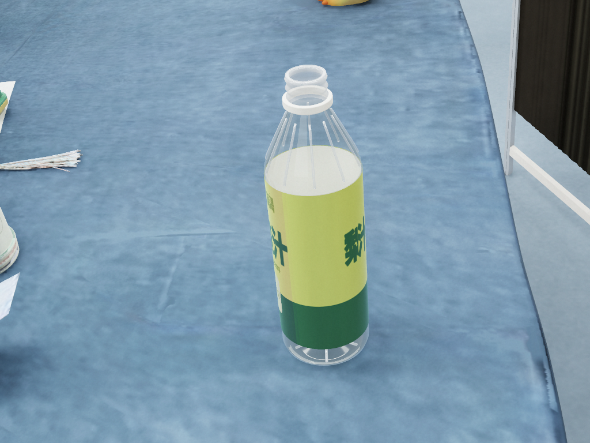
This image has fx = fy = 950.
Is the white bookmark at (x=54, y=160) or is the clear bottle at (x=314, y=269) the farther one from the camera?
The white bookmark is more distant.
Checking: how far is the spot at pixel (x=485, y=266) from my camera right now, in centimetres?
Depth: 74.9 cm.
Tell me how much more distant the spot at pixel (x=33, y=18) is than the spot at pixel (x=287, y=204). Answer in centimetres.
Roughly 68.9 cm farther from the camera.
